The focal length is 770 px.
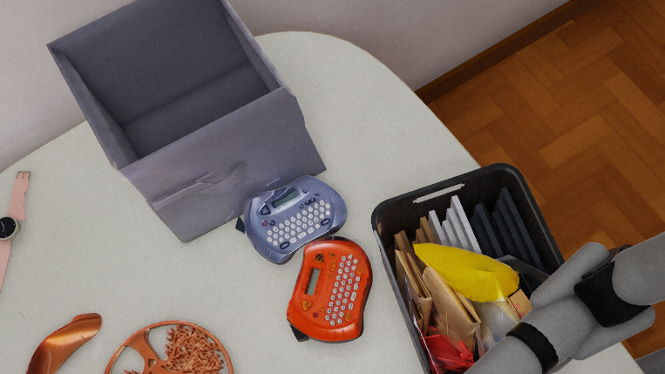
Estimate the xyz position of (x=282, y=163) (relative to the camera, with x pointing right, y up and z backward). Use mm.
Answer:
(-80, 38, -1244)

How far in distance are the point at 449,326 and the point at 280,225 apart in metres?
0.317

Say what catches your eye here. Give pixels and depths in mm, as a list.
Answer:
- blue-grey label maker (272,210): 1228 mm
- pink smartwatch (3,234): 1296 mm
- grey fabric bin (196,141): 1105 mm
- orange label maker (330,289): 1169 mm

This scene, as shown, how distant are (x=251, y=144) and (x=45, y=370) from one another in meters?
0.486

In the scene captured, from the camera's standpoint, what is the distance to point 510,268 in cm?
102.1

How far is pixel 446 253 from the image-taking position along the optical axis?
1025 millimetres

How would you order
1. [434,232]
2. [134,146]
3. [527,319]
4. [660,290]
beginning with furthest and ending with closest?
1. [134,146]
2. [434,232]
3. [527,319]
4. [660,290]

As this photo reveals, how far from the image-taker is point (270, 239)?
1.212m

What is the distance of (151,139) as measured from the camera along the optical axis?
136.3 cm

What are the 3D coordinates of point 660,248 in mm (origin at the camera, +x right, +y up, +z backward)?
(338, -64, -806)

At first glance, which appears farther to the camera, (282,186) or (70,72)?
(282,186)

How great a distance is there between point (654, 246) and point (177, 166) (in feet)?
2.134

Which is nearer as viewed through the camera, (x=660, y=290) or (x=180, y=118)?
(x=660, y=290)

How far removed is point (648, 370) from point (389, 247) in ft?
2.639

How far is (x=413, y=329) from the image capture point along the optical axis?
102.5 cm

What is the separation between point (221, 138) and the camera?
44.44 inches

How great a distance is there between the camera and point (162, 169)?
1.118 m

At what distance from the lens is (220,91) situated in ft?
4.562
